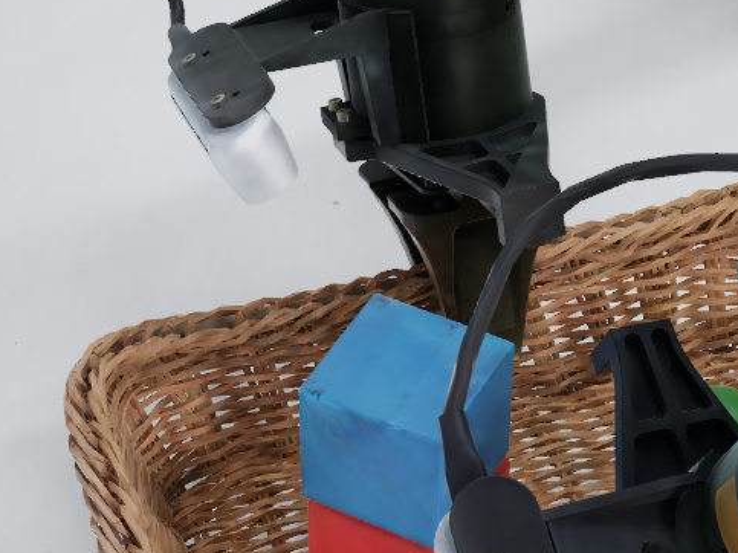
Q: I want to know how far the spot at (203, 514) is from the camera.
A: Approximately 0.883 metres.
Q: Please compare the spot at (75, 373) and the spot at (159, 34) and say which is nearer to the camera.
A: The spot at (75, 373).
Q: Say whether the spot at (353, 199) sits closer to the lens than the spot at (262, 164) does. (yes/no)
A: No.
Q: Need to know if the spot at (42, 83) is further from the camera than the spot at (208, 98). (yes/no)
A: Yes.
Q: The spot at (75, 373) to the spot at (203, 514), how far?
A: Approximately 0.067 metres.
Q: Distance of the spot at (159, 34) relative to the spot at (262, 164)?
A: Approximately 0.366 metres.
